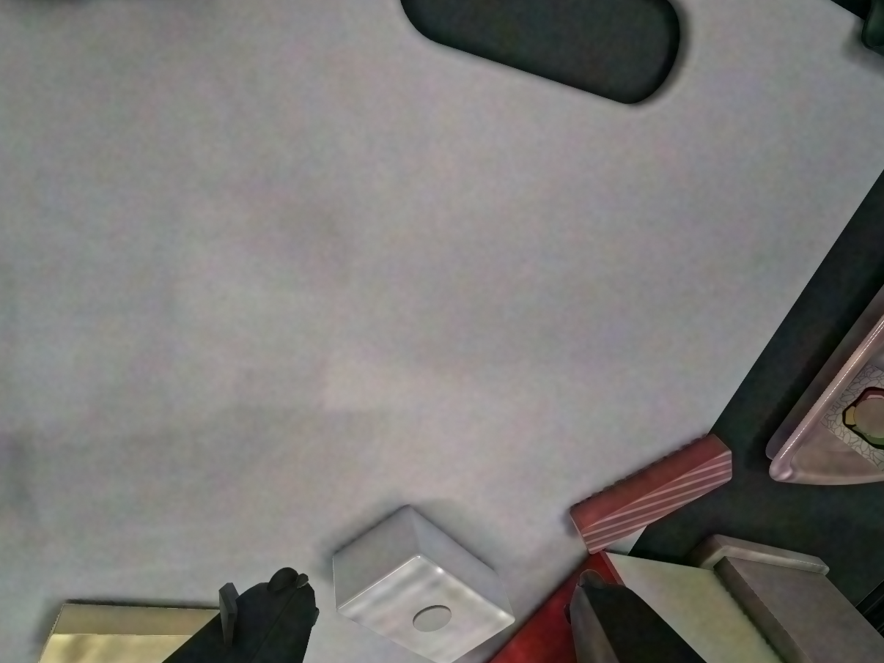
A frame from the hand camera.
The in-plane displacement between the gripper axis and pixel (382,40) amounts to 0.5 inches to the left and 3.8 inches up.
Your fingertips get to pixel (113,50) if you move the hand 2.5 inches to the left, 3.6 inches up and 1.7 inches forward.
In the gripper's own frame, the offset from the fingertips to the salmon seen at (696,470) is 4.3 inches to the right, 2.3 inches down and 4.6 inches forward.
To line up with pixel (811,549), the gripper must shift right.
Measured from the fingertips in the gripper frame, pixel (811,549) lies 10.2 inches to the right, 7.7 inches down and 8.5 inches forward.
